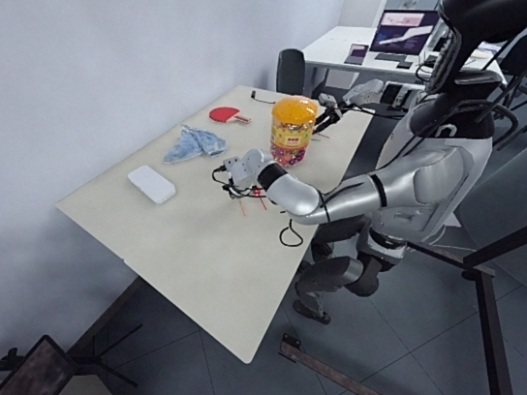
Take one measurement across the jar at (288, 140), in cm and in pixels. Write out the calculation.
Actual size ≈ 13.8 cm
Opposite edges: (269, 139), (308, 142)
Size in pixels = √((308 − 269)² + (142 − 139)²) = 39 px
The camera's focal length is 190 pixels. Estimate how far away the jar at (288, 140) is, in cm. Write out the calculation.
Depth = focal length × actual size ÷ size in pixels = 190 × 13.8 ÷ 39 = 67.2 cm
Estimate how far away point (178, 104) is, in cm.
98.6
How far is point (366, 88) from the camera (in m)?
0.647
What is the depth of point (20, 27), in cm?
49.1
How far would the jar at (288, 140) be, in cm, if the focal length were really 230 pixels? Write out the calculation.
Depth = focal length × actual size ÷ size in pixels = 230 × 13.8 ÷ 39 = 81.4 cm
